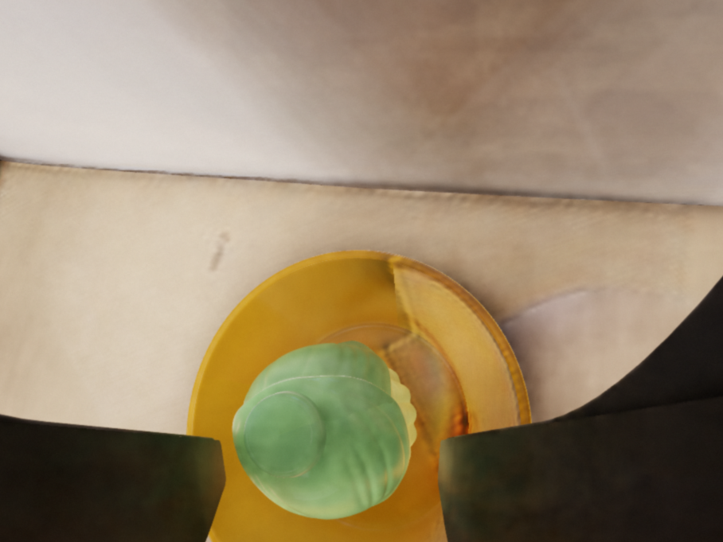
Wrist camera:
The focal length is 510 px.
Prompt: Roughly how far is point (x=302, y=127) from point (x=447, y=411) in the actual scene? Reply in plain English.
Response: In the real scene, point (x=302, y=127) and point (x=447, y=411) are separated by 7.8 cm, point to point.

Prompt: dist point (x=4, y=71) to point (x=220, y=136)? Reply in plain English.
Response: The Euclidean distance from point (x=4, y=71) to point (x=220, y=136) measures 4.7 cm.

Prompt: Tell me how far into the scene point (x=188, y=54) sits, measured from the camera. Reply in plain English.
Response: The depth of point (x=188, y=54) is 9.4 cm.

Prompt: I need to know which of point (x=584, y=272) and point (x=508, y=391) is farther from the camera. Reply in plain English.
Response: In this photo, of point (x=584, y=272) and point (x=508, y=391), the more distant one is point (x=584, y=272).

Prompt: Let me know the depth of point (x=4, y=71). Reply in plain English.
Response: The z-distance from the camera to point (x=4, y=71) is 11.5 cm.

